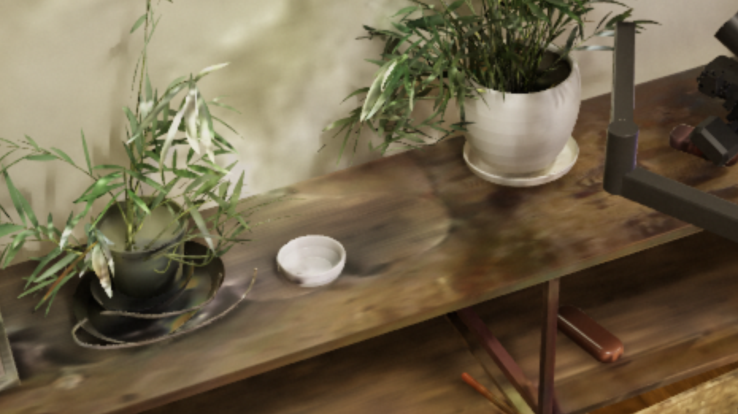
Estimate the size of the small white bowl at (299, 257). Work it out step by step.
Physical size ≈ 9.1 cm
Edge pixels: (277, 260), (344, 260)
Size in pixels = 344 − 277 = 67 px
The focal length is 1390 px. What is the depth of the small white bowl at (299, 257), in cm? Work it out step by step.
Distance from the camera = focal length × physical size ÷ size in pixels = 1390 × 9.1 ÷ 67 = 188.8 cm
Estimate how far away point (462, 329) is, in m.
2.28
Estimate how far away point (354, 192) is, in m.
2.06
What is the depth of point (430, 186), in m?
2.06
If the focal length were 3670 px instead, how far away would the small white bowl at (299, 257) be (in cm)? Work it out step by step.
Distance from the camera = focal length × physical size ÷ size in pixels = 3670 × 9.1 ÷ 67 = 498.5 cm
